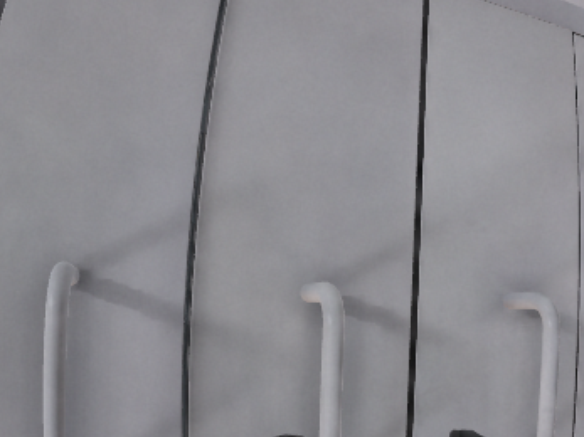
- does point column 376, row 94 sit further than 10 cm away from the lens
Write 1 for yes and 0 for no.
- 1
- Which is at less depth: point column 159, row 394 or point column 488, row 389?
- point column 159, row 394
- Distance of point column 266, row 116 relative to point column 487, row 147?
- roughly 8.6 cm
- How far off is point column 364, row 305 from whoever took this picture?
- Maybe 19.1 cm.
